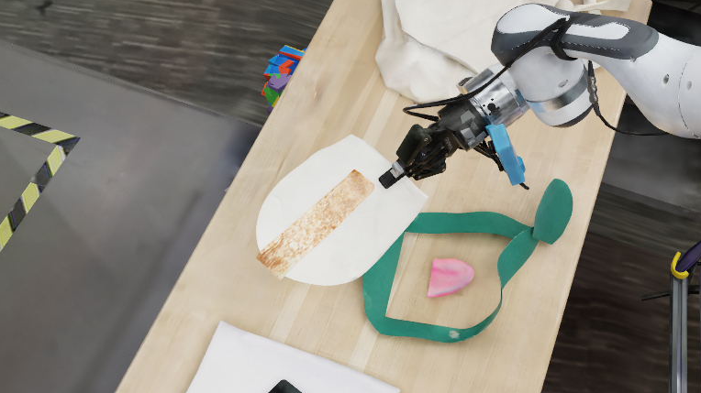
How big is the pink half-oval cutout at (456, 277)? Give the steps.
Actual size ≈ 6.9 cm
Endpoints: (430, 277), (473, 277)
Size in pixels = 473 − 430 = 43 px
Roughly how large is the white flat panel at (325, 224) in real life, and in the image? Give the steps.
Actual size ≈ 23.4 cm
Endpoints: (276, 277), (386, 159)
Size in pixels = √((386 − 276)² + (277 − 159)²) = 161 px
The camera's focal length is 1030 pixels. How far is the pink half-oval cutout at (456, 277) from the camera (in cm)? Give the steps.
Depth = focal length × actual size / size in pixels = 1030 × 6.9 / 43 = 165.3 cm
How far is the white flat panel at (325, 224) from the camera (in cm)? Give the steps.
Depth = focal length × actual size / size in pixels = 1030 × 23.4 / 161 = 149.7 cm
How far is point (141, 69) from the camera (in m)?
3.27
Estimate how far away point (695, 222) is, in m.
3.00
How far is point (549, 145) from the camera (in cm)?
184.1
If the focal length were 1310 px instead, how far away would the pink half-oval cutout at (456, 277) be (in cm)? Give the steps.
Depth = focal length × actual size / size in pixels = 1310 × 6.9 / 43 = 210.2 cm
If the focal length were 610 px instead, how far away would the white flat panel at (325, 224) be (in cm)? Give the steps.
Depth = focal length × actual size / size in pixels = 610 × 23.4 / 161 = 88.7 cm
